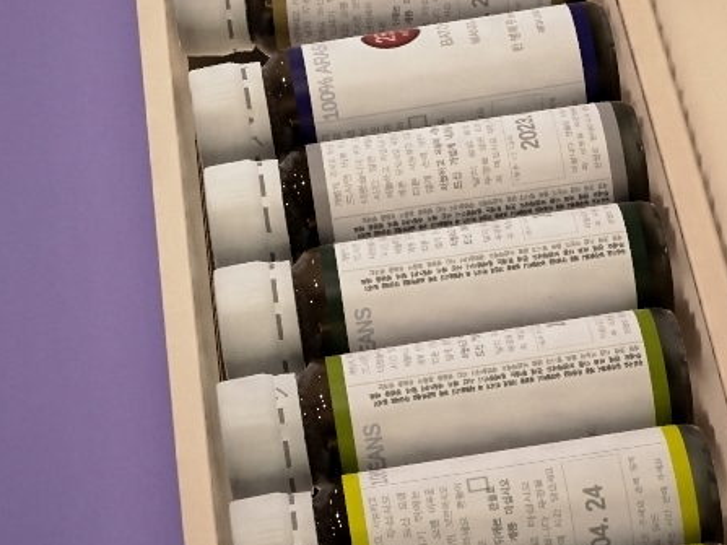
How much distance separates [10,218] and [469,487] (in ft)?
0.399

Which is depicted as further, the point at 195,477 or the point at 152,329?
the point at 152,329

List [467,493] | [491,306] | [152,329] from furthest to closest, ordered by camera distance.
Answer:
1. [152,329]
2. [491,306]
3. [467,493]

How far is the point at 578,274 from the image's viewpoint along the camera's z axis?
1.500 feet

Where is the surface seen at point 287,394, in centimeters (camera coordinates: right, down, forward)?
(-1.3, 2.0, 44.6)

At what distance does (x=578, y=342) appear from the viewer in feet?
1.462

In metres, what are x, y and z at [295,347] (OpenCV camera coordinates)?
(-0.012, 0.013, 0.459)

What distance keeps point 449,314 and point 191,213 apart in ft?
0.173

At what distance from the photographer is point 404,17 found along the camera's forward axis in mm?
507

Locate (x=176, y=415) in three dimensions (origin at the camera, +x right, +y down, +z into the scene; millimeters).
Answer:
(-31, 23, 441)

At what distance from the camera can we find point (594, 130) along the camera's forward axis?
1.556 feet

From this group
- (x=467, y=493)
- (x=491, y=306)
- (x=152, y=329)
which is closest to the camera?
(x=467, y=493)

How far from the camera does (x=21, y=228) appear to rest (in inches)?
19.86

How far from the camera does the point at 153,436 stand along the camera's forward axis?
0.472m

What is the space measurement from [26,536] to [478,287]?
88 mm

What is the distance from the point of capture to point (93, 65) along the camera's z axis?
52.9 cm

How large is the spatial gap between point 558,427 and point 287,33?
10.8 centimetres

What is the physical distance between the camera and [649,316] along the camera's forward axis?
449 mm

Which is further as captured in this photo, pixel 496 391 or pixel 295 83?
pixel 295 83

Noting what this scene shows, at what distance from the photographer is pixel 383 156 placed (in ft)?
1.556

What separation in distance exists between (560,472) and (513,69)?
0.090m
